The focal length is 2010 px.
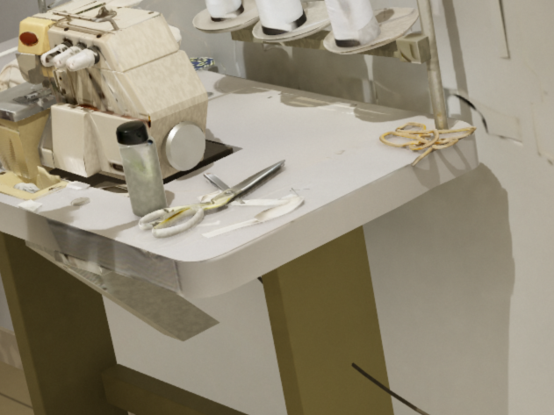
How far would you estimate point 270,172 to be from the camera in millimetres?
2593

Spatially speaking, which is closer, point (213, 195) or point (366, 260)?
point (213, 195)

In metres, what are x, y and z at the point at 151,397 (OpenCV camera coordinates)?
(-0.207, 0.314, 3.311)

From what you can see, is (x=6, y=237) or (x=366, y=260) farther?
(x=6, y=237)

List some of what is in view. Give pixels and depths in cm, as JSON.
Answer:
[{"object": "small bottle", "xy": [142, 203], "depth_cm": 252.8}, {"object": "tan cord", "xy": [435, 141], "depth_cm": 258.3}, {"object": "stand", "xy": [395, 19], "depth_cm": 268.1}]

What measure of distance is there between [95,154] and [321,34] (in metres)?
0.35

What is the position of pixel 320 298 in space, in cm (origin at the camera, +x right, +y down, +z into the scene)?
(6.0, 12.4, 274.4)

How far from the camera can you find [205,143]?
2.64 metres

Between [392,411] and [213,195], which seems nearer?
[213,195]

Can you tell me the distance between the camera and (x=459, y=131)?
2628 millimetres

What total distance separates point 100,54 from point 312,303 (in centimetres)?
44.8

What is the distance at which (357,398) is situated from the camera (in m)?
2.83

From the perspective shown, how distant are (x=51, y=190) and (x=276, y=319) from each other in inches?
13.78

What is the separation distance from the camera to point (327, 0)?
2.62m

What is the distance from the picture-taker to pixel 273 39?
8.924 feet

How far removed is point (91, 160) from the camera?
2.66 metres

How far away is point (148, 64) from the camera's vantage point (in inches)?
102.41

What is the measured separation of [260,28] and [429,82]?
11.53 inches
